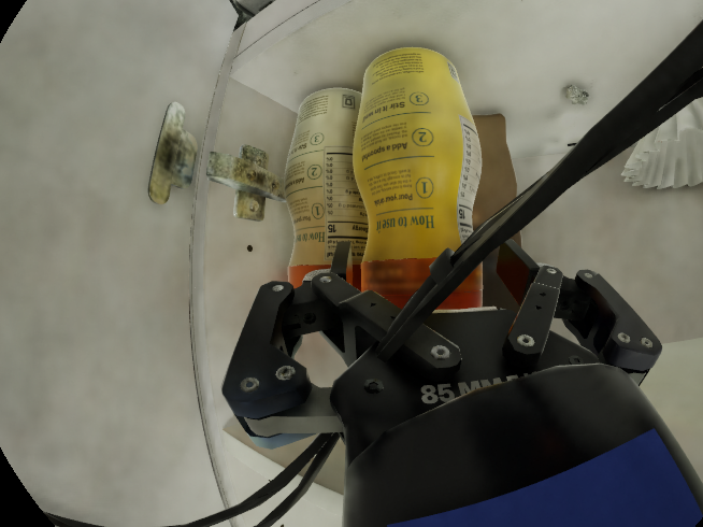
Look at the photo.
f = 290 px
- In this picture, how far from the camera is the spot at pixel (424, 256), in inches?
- 5.6 inches
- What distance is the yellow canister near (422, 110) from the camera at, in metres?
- 0.140 metres
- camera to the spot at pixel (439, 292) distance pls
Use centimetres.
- 6.3 centimetres
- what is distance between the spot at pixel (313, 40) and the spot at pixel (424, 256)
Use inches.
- 6.0 inches
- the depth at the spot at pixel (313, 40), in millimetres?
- 150 millimetres
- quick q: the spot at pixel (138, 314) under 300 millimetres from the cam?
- Yes
